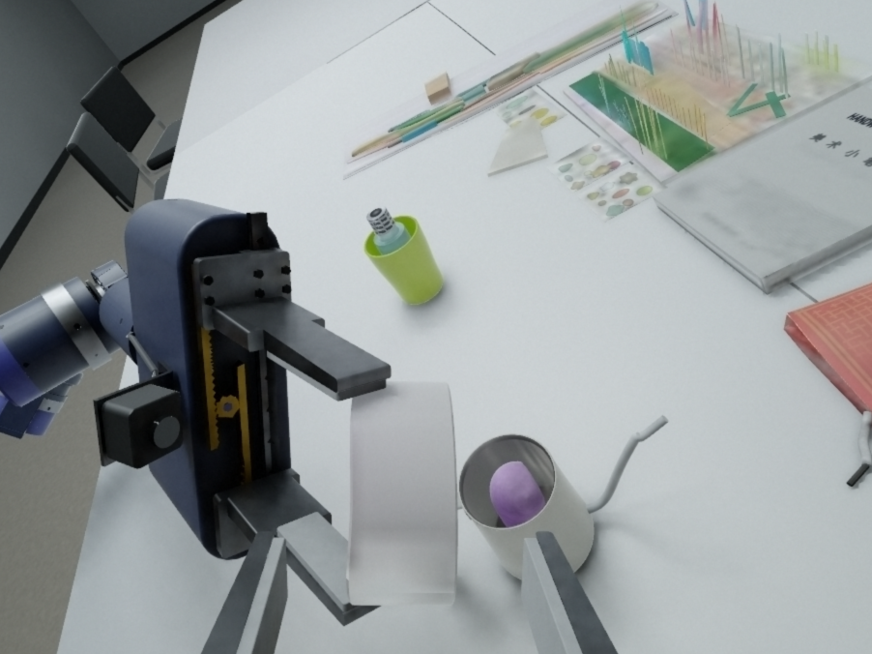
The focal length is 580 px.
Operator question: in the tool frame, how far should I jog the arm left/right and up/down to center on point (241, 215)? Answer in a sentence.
To center point (241, 215) on the tool axis, the gripper moves 6.5 centimeters left and 8.1 centimeters up.
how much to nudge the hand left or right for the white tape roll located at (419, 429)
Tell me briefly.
Probably 0.4 centimeters right.
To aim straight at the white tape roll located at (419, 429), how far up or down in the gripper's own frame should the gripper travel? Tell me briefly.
A correction of 2.9 centimeters up.
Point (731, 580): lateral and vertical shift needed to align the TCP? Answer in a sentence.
Move 22.0 centimeters right and 16.4 centimeters down to align with point (731, 580).
